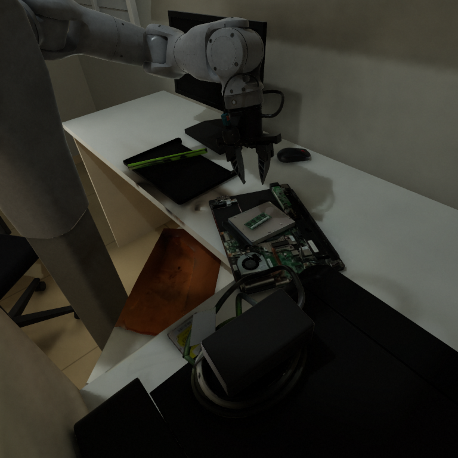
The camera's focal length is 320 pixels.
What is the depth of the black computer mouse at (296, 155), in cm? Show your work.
Physical size ≈ 11.0 cm
Edge pixels: (276, 155), (310, 155)
Size in the image = 310 − 276 = 34 px
Distance = focal length × physical size ÷ size in the image = 320 × 11.0 ÷ 34 = 103.5 cm
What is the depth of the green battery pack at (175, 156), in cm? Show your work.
Physical size ≈ 26.6 cm
Edge pixels: (128, 167), (207, 150)
Size in the image = √((207 − 128)² + (167 − 150)²) = 81 px
Distance = focal length × physical size ÷ size in the image = 320 × 26.6 ÷ 81 = 105.1 cm
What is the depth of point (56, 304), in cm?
163.3
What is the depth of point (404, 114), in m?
0.80
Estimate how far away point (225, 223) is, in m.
0.78
